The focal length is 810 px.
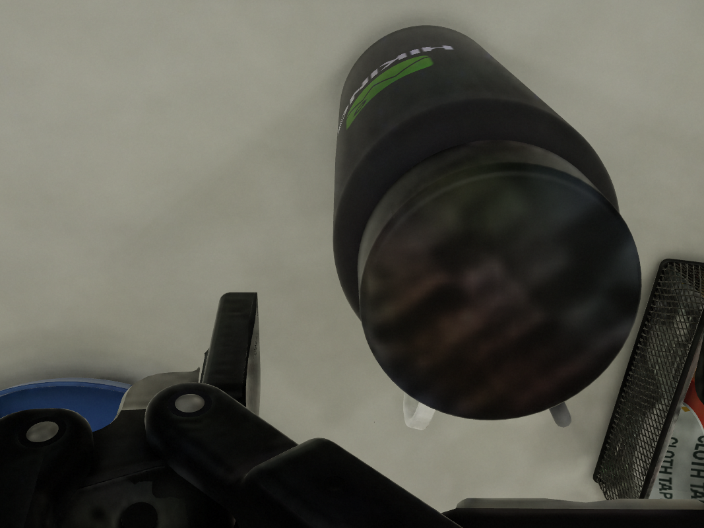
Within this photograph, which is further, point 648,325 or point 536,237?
point 648,325

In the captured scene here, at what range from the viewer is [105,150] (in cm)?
41.0

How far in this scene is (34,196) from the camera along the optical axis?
41.8 centimetres

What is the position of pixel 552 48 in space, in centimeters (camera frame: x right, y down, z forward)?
(9.7, -10.4, 39.7)

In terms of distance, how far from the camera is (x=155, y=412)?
10.9 cm

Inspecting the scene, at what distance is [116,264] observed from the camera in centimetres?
43.4

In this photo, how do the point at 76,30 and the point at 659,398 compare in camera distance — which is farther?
the point at 659,398

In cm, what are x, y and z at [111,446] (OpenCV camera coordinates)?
(-3.3, 2.5, 11.1)

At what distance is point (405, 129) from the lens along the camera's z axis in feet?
0.71

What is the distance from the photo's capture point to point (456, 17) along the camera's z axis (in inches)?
15.33

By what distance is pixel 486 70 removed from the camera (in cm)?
26.7

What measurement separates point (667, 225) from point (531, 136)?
0.830 ft

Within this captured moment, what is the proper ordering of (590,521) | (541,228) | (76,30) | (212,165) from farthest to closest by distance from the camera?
1. (212,165)
2. (76,30)
3. (541,228)
4. (590,521)

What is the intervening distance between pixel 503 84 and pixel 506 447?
0.969ft

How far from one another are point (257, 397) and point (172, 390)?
36mm

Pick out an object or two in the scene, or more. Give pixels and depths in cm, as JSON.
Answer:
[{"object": "black mesh holder", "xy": [690, 270], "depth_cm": 44.2}]

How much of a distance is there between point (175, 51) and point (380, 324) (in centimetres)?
24.5

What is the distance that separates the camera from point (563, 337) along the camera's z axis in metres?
0.20
